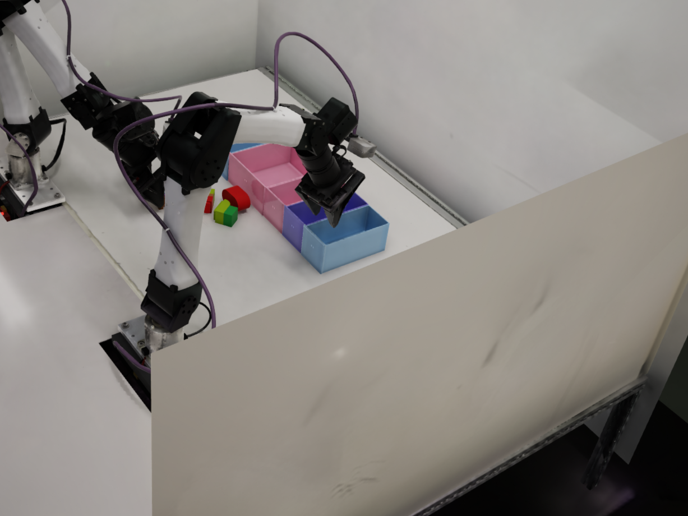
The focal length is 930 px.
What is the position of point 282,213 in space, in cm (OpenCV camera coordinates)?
(-12.8, -9.2, 195.4)

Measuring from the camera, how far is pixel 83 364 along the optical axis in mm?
1631

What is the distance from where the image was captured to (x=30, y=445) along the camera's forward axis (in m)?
1.49

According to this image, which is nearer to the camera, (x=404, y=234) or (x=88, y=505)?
(x=88, y=505)

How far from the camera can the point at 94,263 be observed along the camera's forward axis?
1845 mm

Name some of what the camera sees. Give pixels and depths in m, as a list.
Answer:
- small pink container [280,192]: 2.017 m
- light blue container [368,226]: 2.002 m

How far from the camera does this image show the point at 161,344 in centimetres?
159.3

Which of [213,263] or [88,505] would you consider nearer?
[88,505]

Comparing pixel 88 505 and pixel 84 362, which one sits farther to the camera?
pixel 84 362

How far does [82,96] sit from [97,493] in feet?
2.57

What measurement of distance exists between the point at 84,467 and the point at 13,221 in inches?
26.30

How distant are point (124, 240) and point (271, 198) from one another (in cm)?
31.7

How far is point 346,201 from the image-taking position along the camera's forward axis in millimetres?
1786

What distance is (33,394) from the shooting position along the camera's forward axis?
156.7 centimetres

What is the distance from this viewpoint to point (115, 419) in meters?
1.54

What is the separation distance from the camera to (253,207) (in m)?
2.05

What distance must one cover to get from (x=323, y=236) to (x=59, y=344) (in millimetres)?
579

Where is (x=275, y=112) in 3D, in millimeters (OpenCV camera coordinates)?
(-112, -238, 1528)
